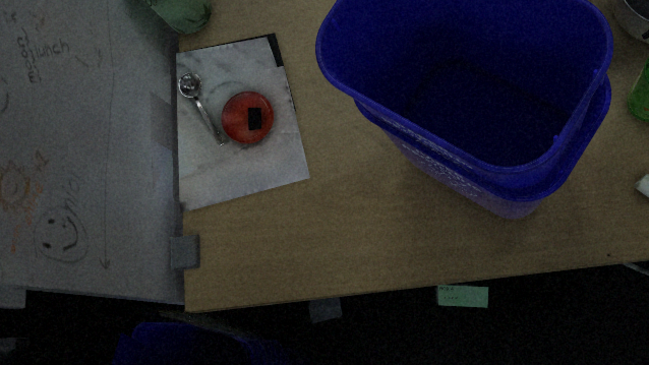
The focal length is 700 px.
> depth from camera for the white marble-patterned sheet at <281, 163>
46.7 inches or so.
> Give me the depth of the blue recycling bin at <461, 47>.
Roughly 38.1 inches from the viewpoint.
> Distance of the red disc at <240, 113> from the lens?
Looks like 47.3 inches.
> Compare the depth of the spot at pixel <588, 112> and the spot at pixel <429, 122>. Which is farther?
The spot at pixel <429, 122>, I'd say.
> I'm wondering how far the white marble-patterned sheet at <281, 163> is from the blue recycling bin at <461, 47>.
The distance is about 14.9 inches.
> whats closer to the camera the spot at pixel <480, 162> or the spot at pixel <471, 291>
the spot at pixel <480, 162>
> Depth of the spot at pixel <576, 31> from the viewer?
About 28.5 inches from the camera.
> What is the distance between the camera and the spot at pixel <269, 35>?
49.0 inches, roughly.
